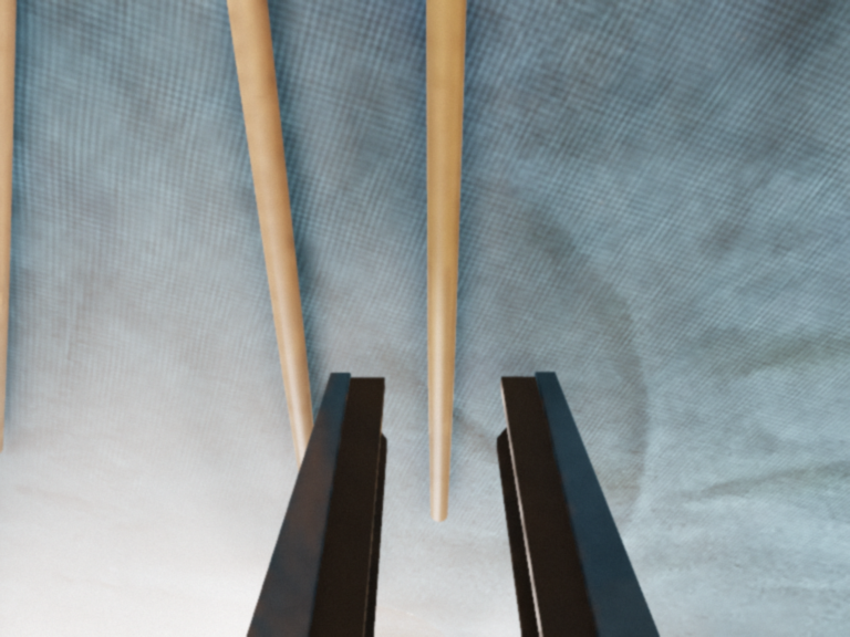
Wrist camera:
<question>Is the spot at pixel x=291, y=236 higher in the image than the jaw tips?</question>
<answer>yes</answer>
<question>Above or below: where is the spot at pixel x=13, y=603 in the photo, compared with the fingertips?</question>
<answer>below</answer>
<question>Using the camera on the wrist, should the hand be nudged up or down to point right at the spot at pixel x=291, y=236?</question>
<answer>up</answer>
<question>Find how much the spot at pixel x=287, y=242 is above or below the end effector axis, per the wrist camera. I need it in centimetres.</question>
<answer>4 up</answer>
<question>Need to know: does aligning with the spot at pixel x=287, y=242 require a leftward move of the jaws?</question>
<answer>yes</answer>
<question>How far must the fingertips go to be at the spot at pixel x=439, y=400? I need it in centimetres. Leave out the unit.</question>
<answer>2</answer>
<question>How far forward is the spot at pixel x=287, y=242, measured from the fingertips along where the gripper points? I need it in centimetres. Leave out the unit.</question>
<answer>1</answer>
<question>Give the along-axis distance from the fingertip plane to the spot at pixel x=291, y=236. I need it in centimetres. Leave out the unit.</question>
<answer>1</answer>
